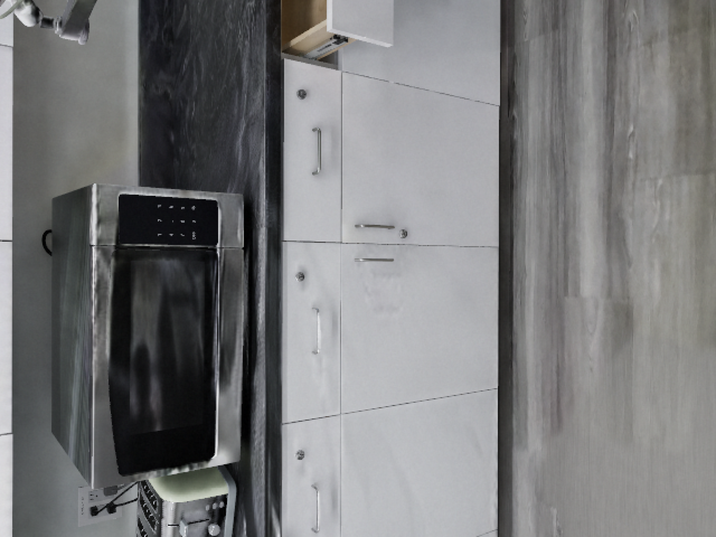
farther-by point (529, 222) vs point (147, 307) (metres)	0.6
point (264, 226) vs the cabinet door seen at (414, 197) nearer	point (264, 226)
estimated depth of point (122, 342) (metres)	1.2
